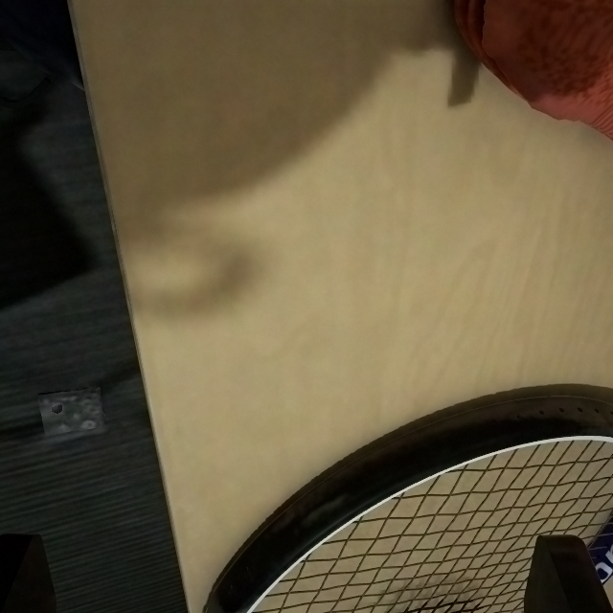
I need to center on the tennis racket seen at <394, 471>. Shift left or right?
Right
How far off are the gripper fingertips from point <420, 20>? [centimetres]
About 13.7 cm
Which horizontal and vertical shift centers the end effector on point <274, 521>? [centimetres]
1.2 cm to the left, 14.3 cm down
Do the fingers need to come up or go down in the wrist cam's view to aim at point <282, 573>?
Down
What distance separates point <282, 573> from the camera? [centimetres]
About 32.2 cm
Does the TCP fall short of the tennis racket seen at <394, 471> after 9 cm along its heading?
Yep
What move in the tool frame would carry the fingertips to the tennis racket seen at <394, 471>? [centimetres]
4.1 cm to the right, 11.0 cm down, 13.2 cm forward
